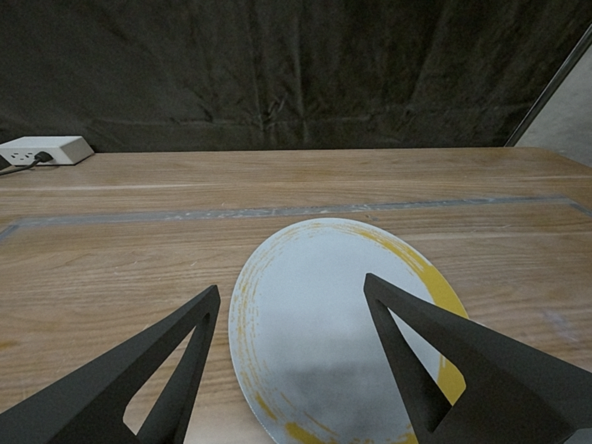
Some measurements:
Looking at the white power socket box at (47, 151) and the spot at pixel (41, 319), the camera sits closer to the spot at pixel (41, 319).
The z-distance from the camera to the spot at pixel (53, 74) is 378 mm.
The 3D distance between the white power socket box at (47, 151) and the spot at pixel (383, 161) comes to 813 mm.
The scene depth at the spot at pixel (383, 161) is 483 mm.
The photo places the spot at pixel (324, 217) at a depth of 328 mm.
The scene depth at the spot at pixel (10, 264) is 252 mm.
